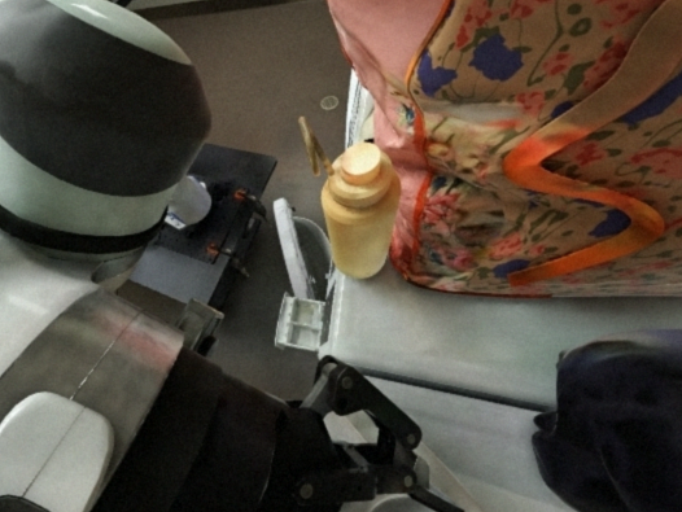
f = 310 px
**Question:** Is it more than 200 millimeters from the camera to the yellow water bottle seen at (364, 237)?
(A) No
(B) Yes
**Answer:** B

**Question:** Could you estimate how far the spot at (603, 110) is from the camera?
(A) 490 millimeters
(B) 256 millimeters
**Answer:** B

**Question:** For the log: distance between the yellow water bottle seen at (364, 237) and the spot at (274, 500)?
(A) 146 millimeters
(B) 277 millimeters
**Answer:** B

